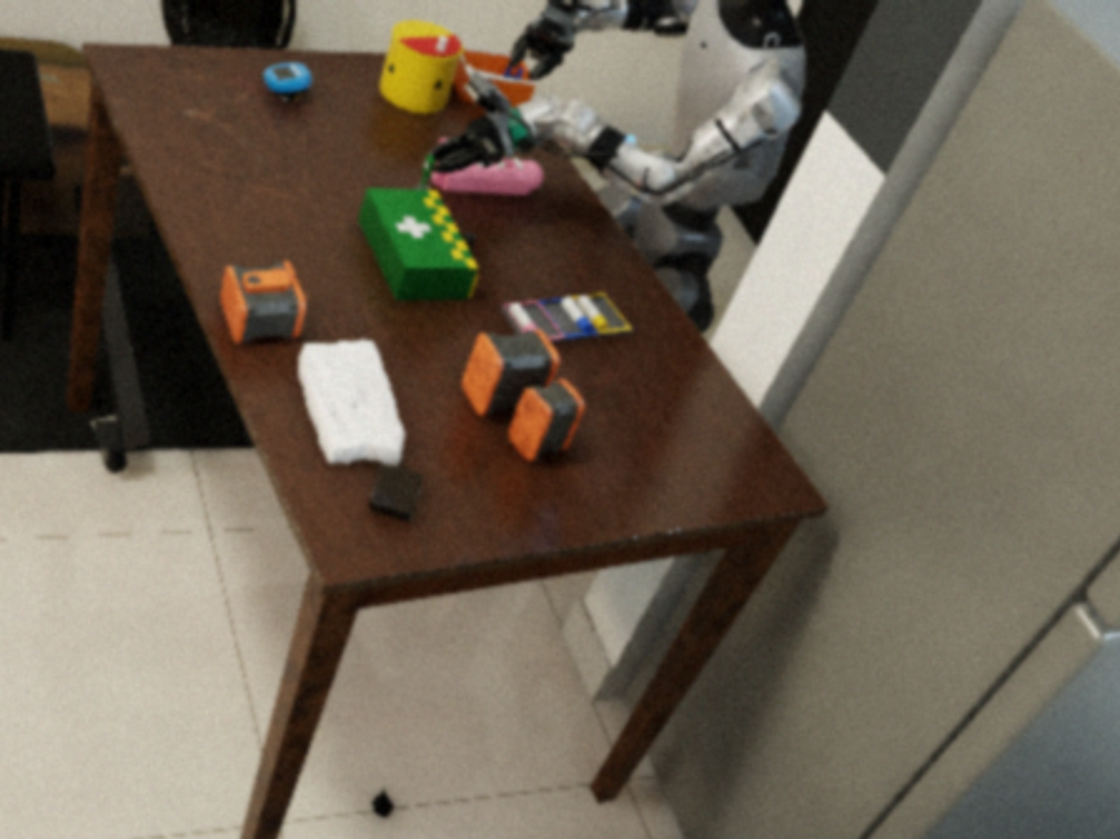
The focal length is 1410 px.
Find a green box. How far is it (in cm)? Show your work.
Position in the image: (412, 269)
Endpoints: (368, 242), (475, 242)
Size in pixels = 475 − 368 = 107 px
Actual size ≈ 15.1 cm
Distance = focal length × actual size / size in pixels = 1410 × 15.1 / 107 = 199.0 cm
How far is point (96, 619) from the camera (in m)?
2.336
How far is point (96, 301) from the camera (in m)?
2.469
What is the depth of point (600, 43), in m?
3.515
